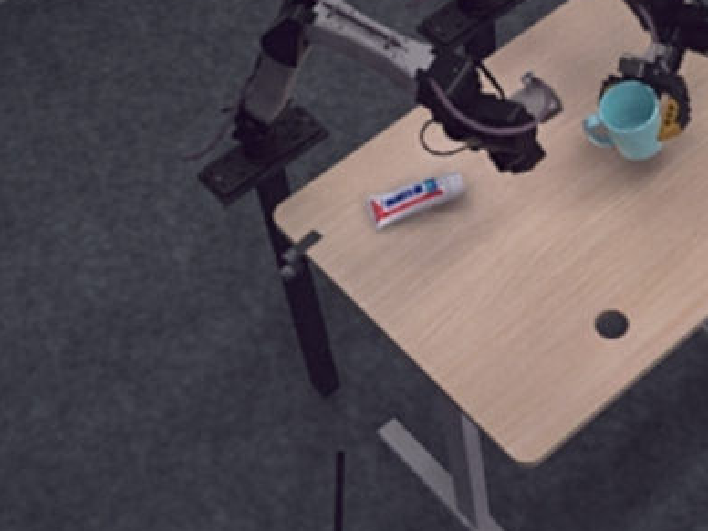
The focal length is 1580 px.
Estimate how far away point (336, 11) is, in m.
2.159
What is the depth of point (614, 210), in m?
2.456
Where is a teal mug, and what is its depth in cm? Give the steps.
Location: (628, 112)
Edge pixels: (602, 99), (660, 148)
Span in the image = sqrt((660 - 602)^2 + (148 - 99)^2) = 76 px
Actual span: about 12.1 cm
Depth = focal length * actual span / span in the image = 1580 * 12.1 / 76 = 251.6 cm
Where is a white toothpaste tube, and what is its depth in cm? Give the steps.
Location: (437, 194)
Edge pixels: (370, 214), (463, 183)
Span in the image = sqrt((463 - 370)^2 + (214 - 183)^2) = 98 px
Actual span: about 15.3 cm
Depth = focal length * actual span / span in the image = 1580 * 15.3 / 98 = 246.7 cm
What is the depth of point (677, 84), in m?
2.394
